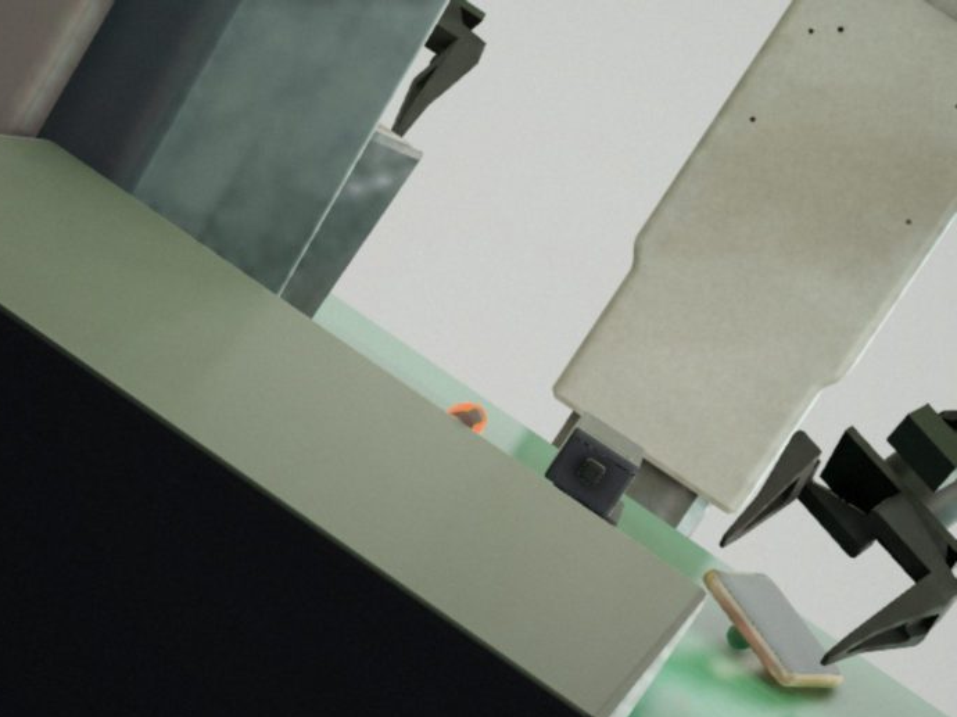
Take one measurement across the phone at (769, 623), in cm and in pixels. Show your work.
True size ≈ 8.5 cm
Edge pixels: (729, 570), (815, 686)
Size in pixels = √((815 - 729)² + (686 - 570)²) = 144 px
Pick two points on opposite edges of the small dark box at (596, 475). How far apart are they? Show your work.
True size ≈ 4.3 cm
Edge pixels: (558, 450), (622, 493)
Size in pixels = √((622 - 558)² + (493 - 450)²) = 77 px
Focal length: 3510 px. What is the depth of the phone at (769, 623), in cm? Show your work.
Distance from the camera = focal length · true size / size in pixels = 3510 · 8.5 / 144 = 207.2 cm
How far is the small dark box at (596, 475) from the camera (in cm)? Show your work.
Distance from the camera = focal length · true size / size in pixels = 3510 · 4.3 / 77 = 196.0 cm
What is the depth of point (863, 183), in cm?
254.6
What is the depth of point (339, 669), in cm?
79.2
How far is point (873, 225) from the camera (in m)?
2.55
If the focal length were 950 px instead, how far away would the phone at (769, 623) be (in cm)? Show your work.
Distance from the camera = focal length · true size / size in pixels = 950 · 8.5 / 144 = 56.1 cm
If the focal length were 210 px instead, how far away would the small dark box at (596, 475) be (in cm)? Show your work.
Distance from the camera = focal length · true size / size in pixels = 210 · 4.3 / 77 = 11.7 cm
